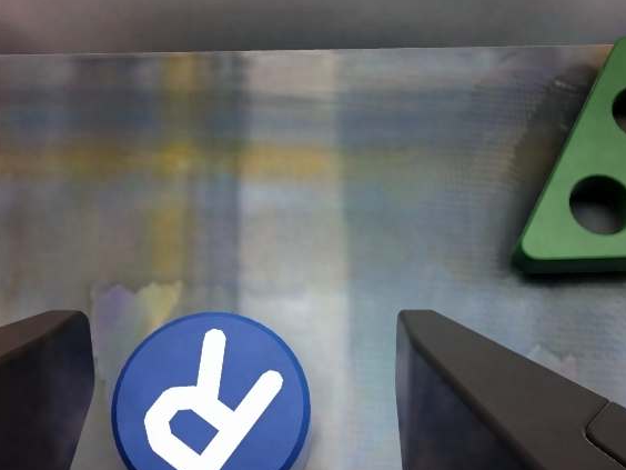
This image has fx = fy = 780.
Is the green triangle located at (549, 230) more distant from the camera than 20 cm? no
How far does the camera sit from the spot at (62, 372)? about 8.2 cm
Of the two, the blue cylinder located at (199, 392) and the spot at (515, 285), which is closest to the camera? the blue cylinder located at (199, 392)
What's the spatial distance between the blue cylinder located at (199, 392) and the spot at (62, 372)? about 3.1 cm
